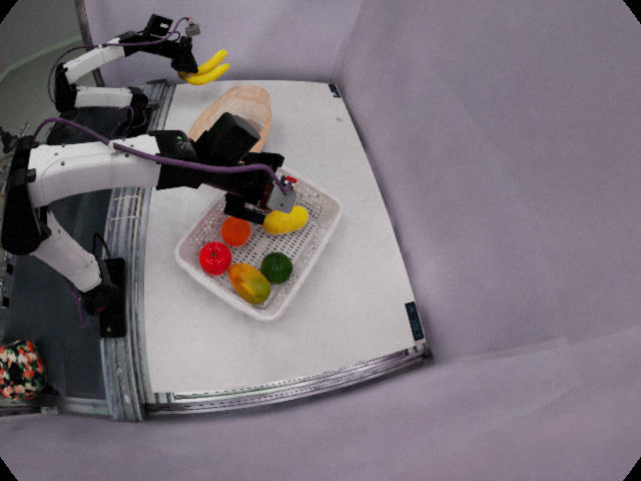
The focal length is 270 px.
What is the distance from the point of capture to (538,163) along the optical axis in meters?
0.336

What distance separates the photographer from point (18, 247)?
0.179 m

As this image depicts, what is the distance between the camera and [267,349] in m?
0.561

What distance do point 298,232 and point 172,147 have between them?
0.431m

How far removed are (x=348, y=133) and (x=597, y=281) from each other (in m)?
0.884

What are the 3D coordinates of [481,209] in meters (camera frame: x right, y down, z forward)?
(0.336, -0.064, 0.484)

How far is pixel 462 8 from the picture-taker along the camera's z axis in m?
0.382

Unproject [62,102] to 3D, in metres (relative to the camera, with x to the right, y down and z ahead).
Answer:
(-0.694, -0.371, 0.403)

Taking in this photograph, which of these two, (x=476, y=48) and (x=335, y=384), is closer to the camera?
(x=476, y=48)

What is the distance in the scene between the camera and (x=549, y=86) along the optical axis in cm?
27.3

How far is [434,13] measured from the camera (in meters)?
0.466

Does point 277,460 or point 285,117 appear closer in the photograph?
point 277,460

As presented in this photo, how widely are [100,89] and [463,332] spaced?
3.919 feet

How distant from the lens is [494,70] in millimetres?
373

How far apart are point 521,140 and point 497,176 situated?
0.091 m

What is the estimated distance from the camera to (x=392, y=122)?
75.8 centimetres
